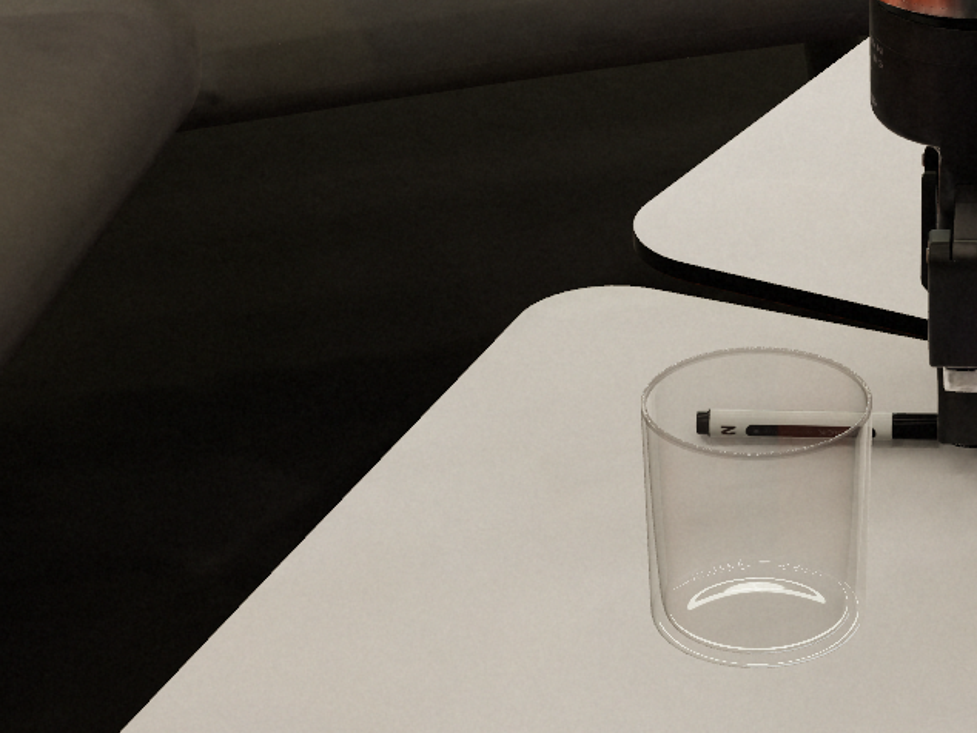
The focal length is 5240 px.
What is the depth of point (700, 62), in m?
3.831
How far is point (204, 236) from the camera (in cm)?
358.1
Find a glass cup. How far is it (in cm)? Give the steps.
Pixel: (783, 595)
Edge pixels: (756, 346), (756, 668)
Size in pixels = 668 − 346 = 322 px
Physical size ≈ 11.8 cm
Distance from the camera = focal length × physical size ÷ size in pixels = 5240 × 11.8 ÷ 322 = 192.0 cm
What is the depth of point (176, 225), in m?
3.596
